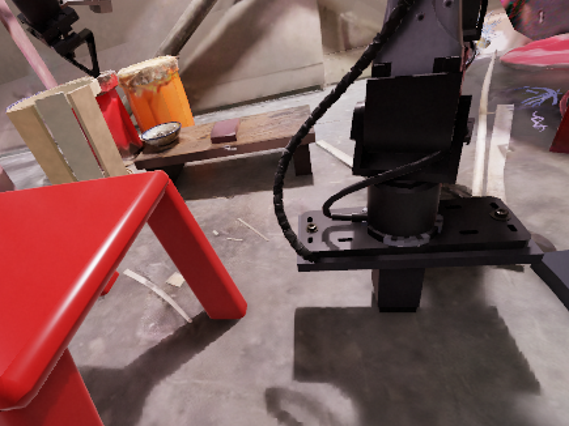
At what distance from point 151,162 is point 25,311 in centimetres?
52.8

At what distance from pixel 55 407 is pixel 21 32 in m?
1.114

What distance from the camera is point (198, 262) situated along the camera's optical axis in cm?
36.8

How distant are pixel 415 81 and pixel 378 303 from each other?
0.803 ft

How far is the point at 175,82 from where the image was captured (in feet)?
2.899

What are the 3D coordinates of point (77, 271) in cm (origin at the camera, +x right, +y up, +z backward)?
(-14.9, -4.2, -20.7)

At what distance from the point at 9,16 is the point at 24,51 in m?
0.095

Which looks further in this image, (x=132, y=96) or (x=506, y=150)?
(x=132, y=96)

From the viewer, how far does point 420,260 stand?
31.8 cm

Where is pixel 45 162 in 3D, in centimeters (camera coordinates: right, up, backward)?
(-49.3, 10.4, -58.6)

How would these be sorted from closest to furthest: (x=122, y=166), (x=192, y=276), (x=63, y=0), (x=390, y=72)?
(x=390, y=72), (x=192, y=276), (x=63, y=0), (x=122, y=166)

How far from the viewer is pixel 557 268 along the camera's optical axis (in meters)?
0.399

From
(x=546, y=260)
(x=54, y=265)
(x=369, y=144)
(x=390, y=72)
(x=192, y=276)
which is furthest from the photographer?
(x=546, y=260)

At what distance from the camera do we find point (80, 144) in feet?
1.953

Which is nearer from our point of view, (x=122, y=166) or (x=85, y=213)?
(x=85, y=213)

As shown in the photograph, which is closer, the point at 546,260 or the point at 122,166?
the point at 546,260

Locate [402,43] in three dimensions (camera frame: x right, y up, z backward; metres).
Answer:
(0.087, 0.129, -0.259)

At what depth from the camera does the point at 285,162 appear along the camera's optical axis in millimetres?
307

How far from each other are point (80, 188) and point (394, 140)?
31.9cm

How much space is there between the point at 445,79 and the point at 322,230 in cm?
17.2

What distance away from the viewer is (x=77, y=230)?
0.251 m

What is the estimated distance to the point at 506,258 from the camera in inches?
12.22

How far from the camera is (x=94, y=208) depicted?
0.913ft
